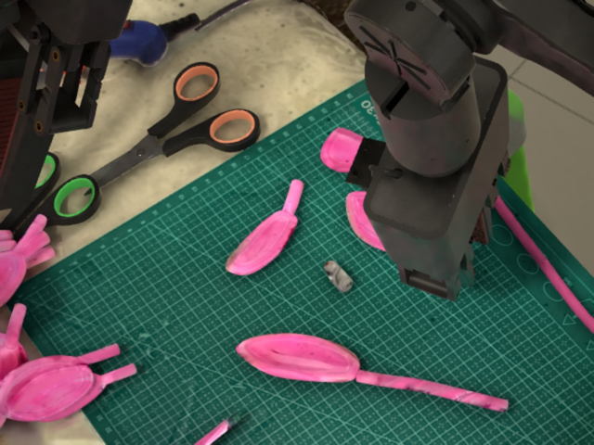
Along the camera's viewing axis, the long pink petal at pixel (288, 360) is 1.114 meters out.
The 3D distance between the blue glue gun at pixel (152, 41) and the long pink petal at pixel (288, 360) comes to 0.256 meters.
The picture puts the green handled scissors at pixel (57, 199) at a depth of 1.190 meters.
The green handled scissors at pixel (57, 199) lie at a distance from the spot at pixel (331, 218) of about 0.176 meters.
The picture puts the blue glue gun at pixel (152, 41) at a depth of 1.241 meters.
The camera is separated from the long stemmed pink petals at pixel (235, 416) by 1.088 meters.
The orange handled scissors at pixel (207, 126) are at a depth of 1.213 meters.
